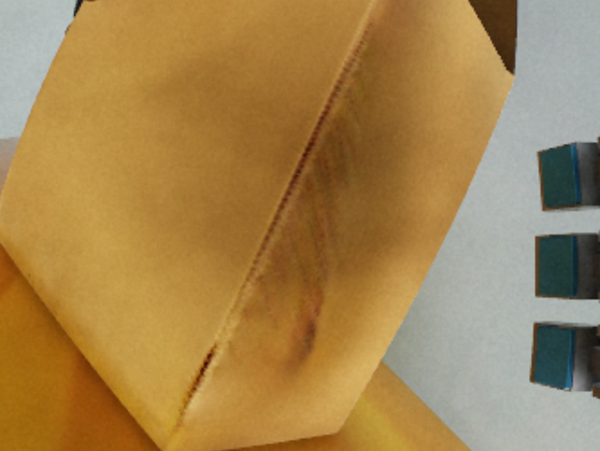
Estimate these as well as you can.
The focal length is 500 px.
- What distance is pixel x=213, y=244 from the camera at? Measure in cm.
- 17 centimetres.
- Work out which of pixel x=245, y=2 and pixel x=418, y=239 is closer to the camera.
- Pixel x=245, y=2.
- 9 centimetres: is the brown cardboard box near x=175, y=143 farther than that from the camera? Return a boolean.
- True
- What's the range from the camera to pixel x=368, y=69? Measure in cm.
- 16 centimetres.
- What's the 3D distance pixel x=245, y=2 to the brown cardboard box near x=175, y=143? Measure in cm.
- 7 centimetres.
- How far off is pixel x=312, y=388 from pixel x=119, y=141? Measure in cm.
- 14 centimetres.
